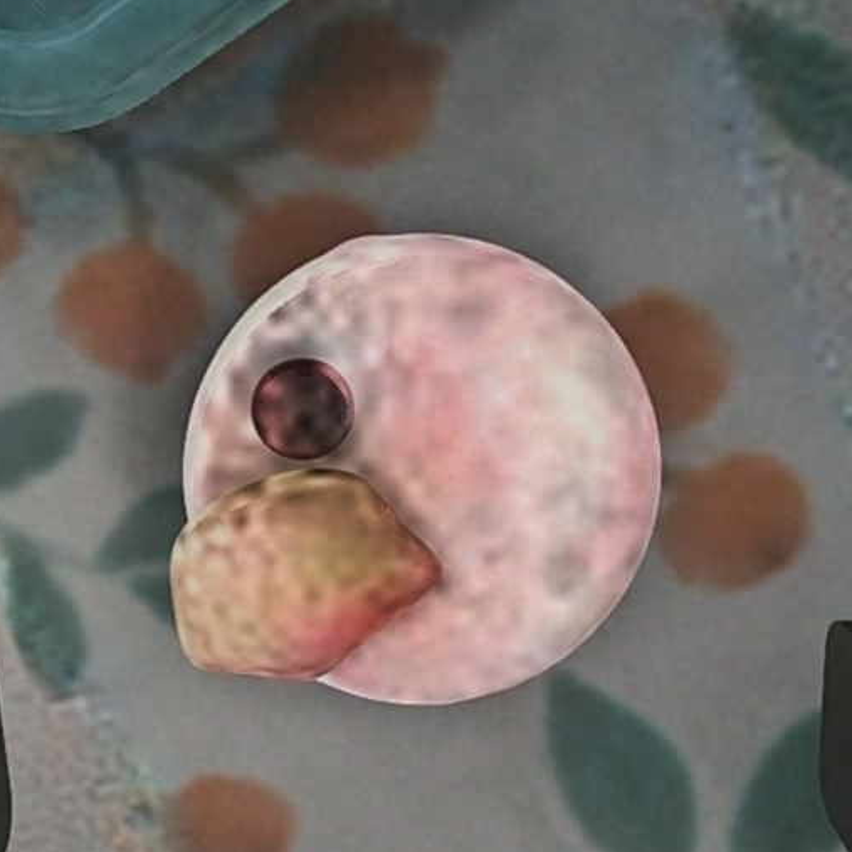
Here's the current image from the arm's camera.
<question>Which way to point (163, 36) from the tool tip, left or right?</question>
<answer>Left.</answer>
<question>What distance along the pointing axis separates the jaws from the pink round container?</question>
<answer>43 mm.</answer>
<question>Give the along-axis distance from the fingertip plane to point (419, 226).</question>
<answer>74 mm.</answer>
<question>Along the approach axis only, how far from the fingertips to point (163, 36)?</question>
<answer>25 mm.</answer>
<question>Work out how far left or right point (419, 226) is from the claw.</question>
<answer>Right by 2 mm.</answer>
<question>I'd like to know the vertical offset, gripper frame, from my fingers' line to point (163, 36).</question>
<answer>Up by 68 mm.</answer>
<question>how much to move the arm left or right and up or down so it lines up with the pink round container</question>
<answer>Left by 3 mm; up by 26 mm.</answer>
